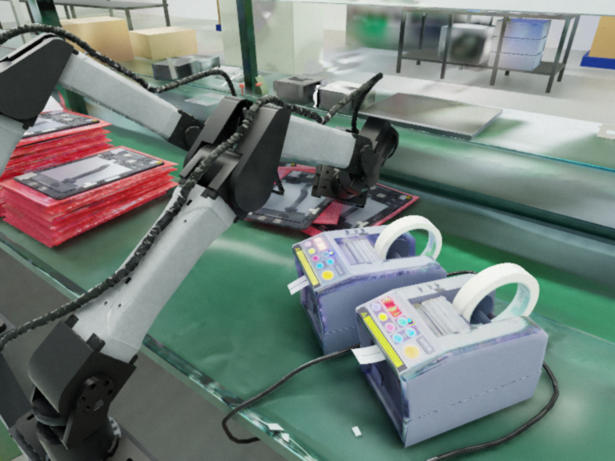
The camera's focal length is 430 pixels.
Operator: Who is nearer to the camera, the grey tape dispenser located at x=443, y=389 or the white tape roll located at x=523, y=298?
Robot: The grey tape dispenser.
Operator: Distance from camera to the point at x=290, y=197: does it exceed 20 in?
Robot: Yes.
Operator: The black power cable located at x=240, y=408 is how far from the camera?
Robot: 20.5 in.
Operator: Compared with the point at x=138, y=96, is the point at x=398, y=163 farther from the camera?
Robot: Yes.
Operator: Is the point at x=430, y=387 further back in the scene than the point at x=418, y=113?
Robot: No.
Operator: How distant is the black power cable located at x=240, y=408 from the white tape roll located at x=523, y=298?
Robot: 14.4 in.
Operator: What's the camera's distance to the point at x=198, y=401?
Robot: 54.4 in.
